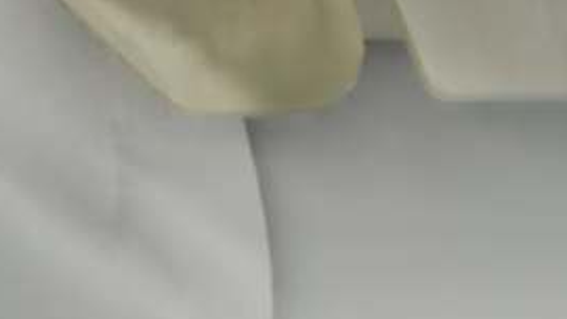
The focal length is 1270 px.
> Compute the depth of the point at <217, 200> in camera coordinates. [mm]
Approx. 200 millimetres
> how far apart the point at <267, 7> and the point at <559, 244>
[mm]
Approx. 74 millimetres
> Which of the point at <559, 244> and the point at <267, 7> is at the front, depth-wise?
The point at <267, 7>
> Let me check the distance from the point at <217, 200> to the point at <320, 246>. [mm]
Approx. 18 millimetres
> How far is the point at <540, 47> from where the picture was taken? [mm]
Approx. 179 millimetres
